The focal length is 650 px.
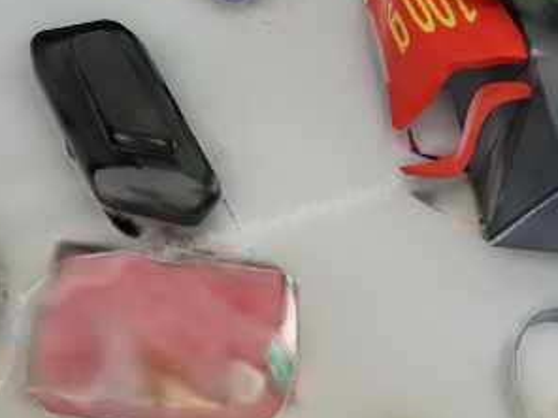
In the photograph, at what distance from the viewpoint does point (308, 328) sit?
1.018ft

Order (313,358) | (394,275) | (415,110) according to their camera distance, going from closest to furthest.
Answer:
1. (313,358)
2. (394,275)
3. (415,110)

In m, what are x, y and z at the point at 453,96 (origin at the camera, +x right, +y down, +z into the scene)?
(0.108, -0.069, 0.391)

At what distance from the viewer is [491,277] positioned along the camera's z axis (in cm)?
34.7

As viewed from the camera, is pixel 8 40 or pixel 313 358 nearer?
pixel 313 358

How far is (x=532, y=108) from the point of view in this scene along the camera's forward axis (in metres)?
0.315

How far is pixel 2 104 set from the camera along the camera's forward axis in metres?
0.324

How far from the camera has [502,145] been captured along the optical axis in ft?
1.118

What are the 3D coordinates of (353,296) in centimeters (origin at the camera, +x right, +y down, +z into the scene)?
(3.8, 4.4, 32.3)

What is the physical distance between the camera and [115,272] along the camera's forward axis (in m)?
0.296

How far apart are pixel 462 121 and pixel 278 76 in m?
0.113

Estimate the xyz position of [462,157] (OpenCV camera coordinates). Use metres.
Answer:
(0.096, -0.027, 0.330)

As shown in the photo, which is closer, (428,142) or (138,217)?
(138,217)

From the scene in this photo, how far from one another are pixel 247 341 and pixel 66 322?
0.248 ft

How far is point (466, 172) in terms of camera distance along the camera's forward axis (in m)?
0.374

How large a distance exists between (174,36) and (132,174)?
98mm

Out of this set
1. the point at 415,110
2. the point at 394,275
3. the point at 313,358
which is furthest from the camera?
the point at 415,110

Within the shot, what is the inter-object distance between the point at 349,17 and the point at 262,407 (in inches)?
9.56

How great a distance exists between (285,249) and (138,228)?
0.070 m

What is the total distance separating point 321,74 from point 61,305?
0.624 ft

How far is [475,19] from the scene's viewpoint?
0.333 m

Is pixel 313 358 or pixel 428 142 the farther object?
pixel 428 142

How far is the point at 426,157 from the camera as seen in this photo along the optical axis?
0.371 meters
